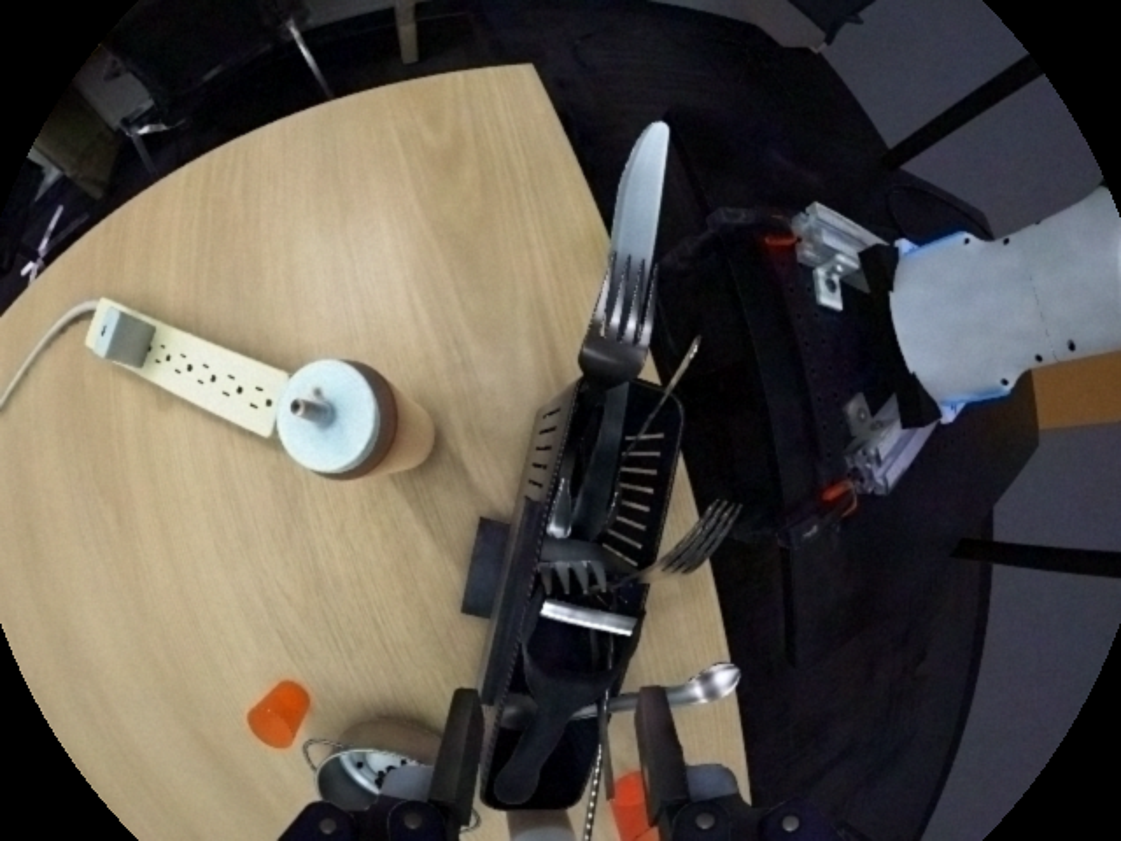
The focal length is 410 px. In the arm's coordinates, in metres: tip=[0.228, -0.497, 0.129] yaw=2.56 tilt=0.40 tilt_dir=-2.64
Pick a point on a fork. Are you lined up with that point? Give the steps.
Fork: pixel (559, 570)
Going straight down, the gripper lands at: (530, 620)
Gap right in the picture ≈ 0.008 m
Gap up in the picture ≈ 0.032 m
Picture right, in the arm's axes = (cos(yaw), sin(yaw)) = (cos(2.56), sin(2.56)) = (-0.836, 0.549)
Picture up, in the arm's axes = (-sin(yaw), cos(yaw)) = (-0.549, -0.836)
Move = gap right × picture right + gap up × picture up = 0.008 × (-0.836, 0.549) + 0.032 × (-0.549, -0.836) = (-0.024, -0.022) m
New position = tip + move = (0.228, -0.497) + (-0.024, -0.022) = (0.204, -0.519) m
Length of the move = √((-0.024)² + (-0.022)²) = 0.033 m
Lined up (within 0.02 m)? 0.033 ≥ 0.02, so no
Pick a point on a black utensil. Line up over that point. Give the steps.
Black utensil: pixel (522, 775)
Going straight down, the gripper lands at: (530, 620)
Gap right in the picture ≈ -0.006 m
Gap up in the picture ≈ -0.094 m
Picture right, in the arm's axes = (cos(yaw), sin(yaw)) = (cos(2.56), sin(2.56)) = (-0.836, 0.549)
Picture up, in the arm's axes = (-sin(yaw), cos(yaw)) = (-0.549, -0.836)
Move = gap right × picture right + gap up × picture up = -0.006 × (-0.836, 0.549) + (-0.094) × (-0.549, -0.836) = (0.057, 0.075) m
New position = tip + move = (0.228, -0.497) + (0.057, 0.075) = (0.285, -0.422) m
Length of the move = √(0.057² + 0.075²) = 0.094 m
Lined up to begin with (within 0.02 m)? 0.094 ≥ 0.02, so no
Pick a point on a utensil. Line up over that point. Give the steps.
Utensil: pixel (726, 682)
Going straight down, the gripper lands at: (530, 620)
Gap right in the picture ≈ 0.084 m
Gap up in the picture ≈ -0.032 m
Picture right, in the arm's axes = (cos(yaw), sin(yaw)) = (cos(2.56), sin(2.56)) = (-0.836, 0.549)
Picture up, in the arm's axes = (-sin(yaw), cos(yaw)) = (-0.549, -0.836)
Move = gap right × picture right + gap up × picture up = 0.084 × (-0.836, 0.549) + (-0.032) × (-0.549, -0.836) = (-0.053, 0.073) m
New position = tip + move = (0.228, -0.497) + (-0.053, 0.073) = (0.175, -0.424) m
Length of the move = √((-0.053)² + 0.073²) = 0.090 m
Lined up to begin with (within 0.02 m)? 0.090 ≥ 0.02, so no
